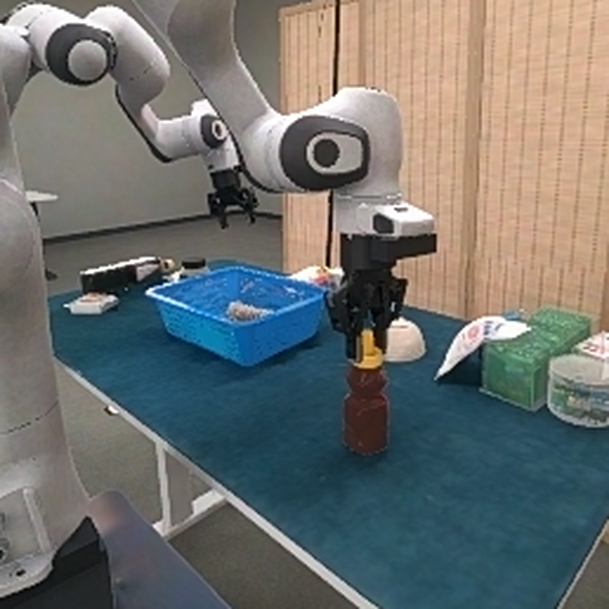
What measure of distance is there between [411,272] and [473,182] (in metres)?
0.44

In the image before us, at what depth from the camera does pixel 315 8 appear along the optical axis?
196.6 centimetres

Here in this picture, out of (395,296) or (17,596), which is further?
(395,296)

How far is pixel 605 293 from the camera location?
1.38 metres

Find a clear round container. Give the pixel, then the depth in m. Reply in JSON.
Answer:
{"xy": [598, 407], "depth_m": 0.751}

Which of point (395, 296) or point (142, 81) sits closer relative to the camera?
point (395, 296)

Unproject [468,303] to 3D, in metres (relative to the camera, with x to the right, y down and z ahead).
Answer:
(0.587, -0.016, 1.805)

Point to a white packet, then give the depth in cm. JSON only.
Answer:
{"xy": [496, 326], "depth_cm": 85.8}

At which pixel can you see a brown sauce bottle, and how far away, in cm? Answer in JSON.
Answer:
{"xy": [359, 404], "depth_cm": 70.3}

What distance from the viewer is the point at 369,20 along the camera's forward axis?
5.990 feet

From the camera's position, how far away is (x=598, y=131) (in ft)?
4.26

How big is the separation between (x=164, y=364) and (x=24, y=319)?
54.6 centimetres

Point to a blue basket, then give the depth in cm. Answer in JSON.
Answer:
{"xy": [182, 324], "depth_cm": 110.2}

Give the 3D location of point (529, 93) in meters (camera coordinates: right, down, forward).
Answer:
(0.682, -0.639, 1.435)

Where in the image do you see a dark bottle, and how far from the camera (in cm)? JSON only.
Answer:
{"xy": [107, 277], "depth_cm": 146.2}

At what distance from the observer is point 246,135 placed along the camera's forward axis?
0.64m

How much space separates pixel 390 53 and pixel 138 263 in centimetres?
117.6

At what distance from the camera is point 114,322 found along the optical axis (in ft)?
4.19

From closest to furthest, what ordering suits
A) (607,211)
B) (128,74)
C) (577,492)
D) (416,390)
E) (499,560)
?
(499,560) → (577,492) → (416,390) → (128,74) → (607,211)

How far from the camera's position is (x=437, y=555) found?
0.57 metres

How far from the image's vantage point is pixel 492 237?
166.7cm

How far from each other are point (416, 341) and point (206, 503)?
1128 mm
